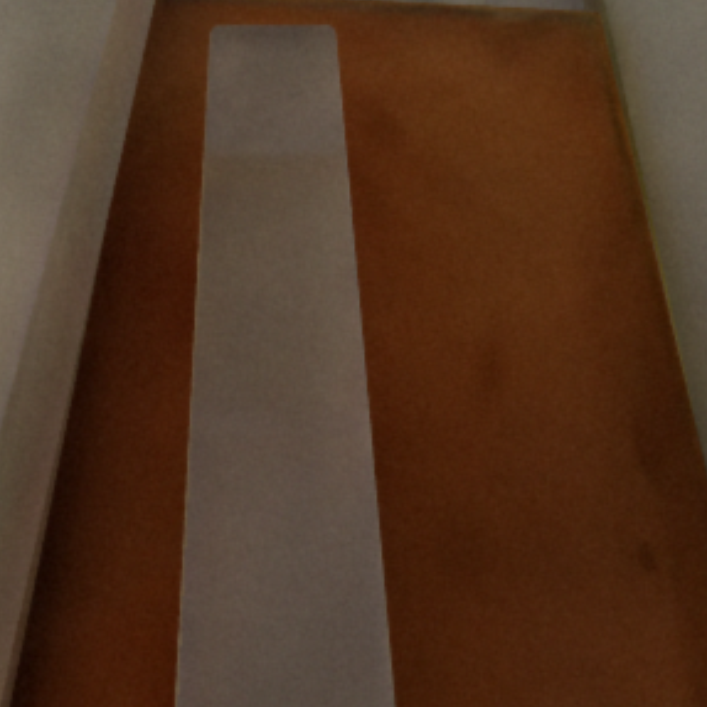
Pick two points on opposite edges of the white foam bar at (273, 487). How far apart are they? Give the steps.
Physical span ≈ 2.9 cm
Opposite edges: (187, 487), (376, 487)
Apparent span = 376 - 187 = 189 px
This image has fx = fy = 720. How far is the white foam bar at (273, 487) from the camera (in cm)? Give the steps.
Depth = focal length * physical span / apparent span = 720 * 2.9 / 189 = 11.0 cm
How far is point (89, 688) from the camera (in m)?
0.167
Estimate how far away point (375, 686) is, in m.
0.096
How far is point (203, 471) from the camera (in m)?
0.111
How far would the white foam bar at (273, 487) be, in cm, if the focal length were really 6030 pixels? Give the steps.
Depth = focal length * physical span / apparent span = 6030 * 2.9 / 189 = 92.5 cm
